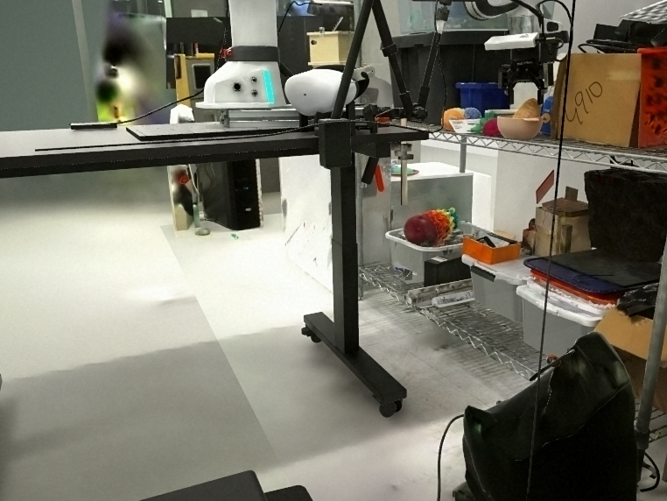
> Which one is more in the foreground, the rainbow toy @ (430, 233) or the pink bowl @ (531, 125)?
the pink bowl
> What is the depth value of pixel (185, 342)? No need to be exact. Spell it out.
two hundred eleven centimetres
> The virtual reality headset @ (319, 85) is how far from the camera? No need to be exact. Spell it out.
one hundred twenty-eight centimetres
> Where along the depth axis is the navy lid @ (585, 285), counting from the camera? No need to be exact. Spell it out.
one hundred fifty-two centimetres
> Which one is deeper in the image, pixel (132, 449) or pixel (336, 134)?
pixel (132, 449)
> What's the depth of pixel (506, 391) in this frame? No need to be exact. Spell it out.
one hundred seventy-one centimetres
